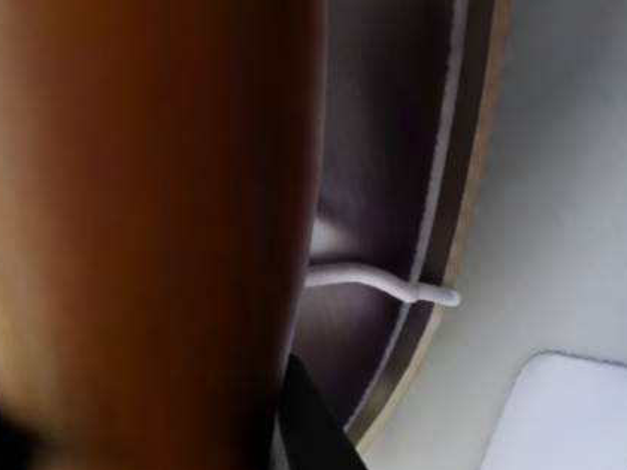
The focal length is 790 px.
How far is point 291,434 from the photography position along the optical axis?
0.230 ft

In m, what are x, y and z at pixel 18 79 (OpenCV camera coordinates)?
(-0.019, -0.010, 0.051)

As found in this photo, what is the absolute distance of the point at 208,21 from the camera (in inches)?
1.99

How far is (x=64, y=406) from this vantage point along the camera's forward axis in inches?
2.61

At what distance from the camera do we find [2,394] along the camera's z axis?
0.226ft

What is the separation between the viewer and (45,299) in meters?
0.06

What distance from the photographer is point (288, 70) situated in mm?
56

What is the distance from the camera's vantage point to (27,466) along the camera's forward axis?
0.230ft

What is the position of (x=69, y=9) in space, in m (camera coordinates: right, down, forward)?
(-0.015, -0.014, 0.048)

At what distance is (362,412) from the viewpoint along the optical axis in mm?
183

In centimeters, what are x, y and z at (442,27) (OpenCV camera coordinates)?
(2.1, -3.4, 13.8)

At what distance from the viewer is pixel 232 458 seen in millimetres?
72

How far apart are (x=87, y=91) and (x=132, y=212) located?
0.034ft
